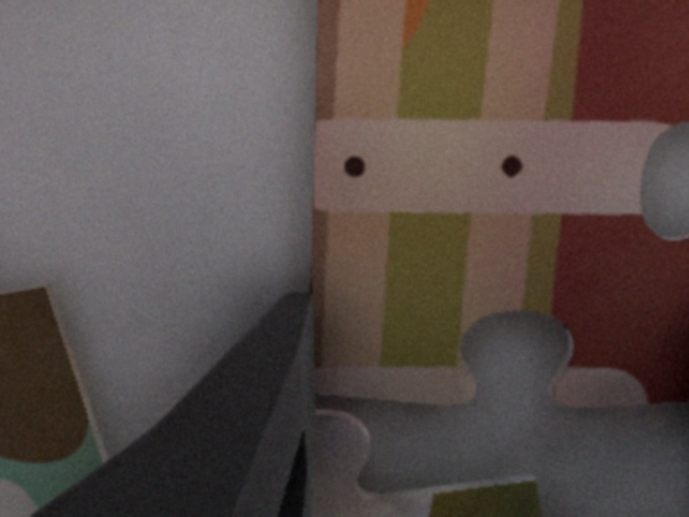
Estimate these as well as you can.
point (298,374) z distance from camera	0.064 m
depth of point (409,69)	0.078 m
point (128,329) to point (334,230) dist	0.027 m
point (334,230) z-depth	0.082 m
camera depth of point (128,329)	0.088 m
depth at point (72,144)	0.083 m
